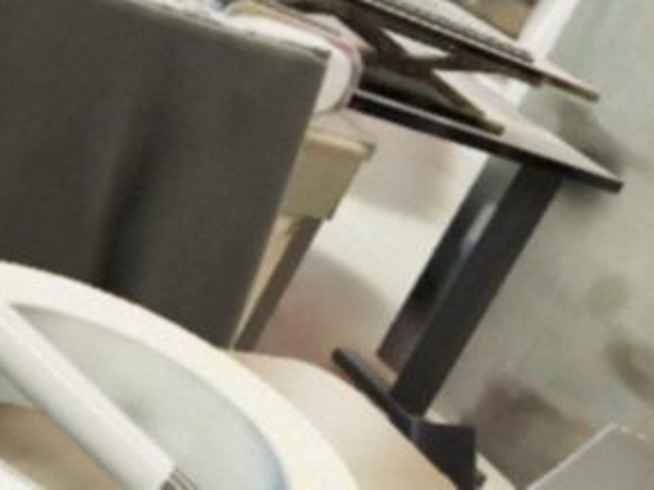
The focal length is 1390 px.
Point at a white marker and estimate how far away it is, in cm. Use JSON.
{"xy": [129, 463], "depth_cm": 26.8}
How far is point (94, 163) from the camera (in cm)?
103.4
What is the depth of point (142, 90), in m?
1.024
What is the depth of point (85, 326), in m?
0.299
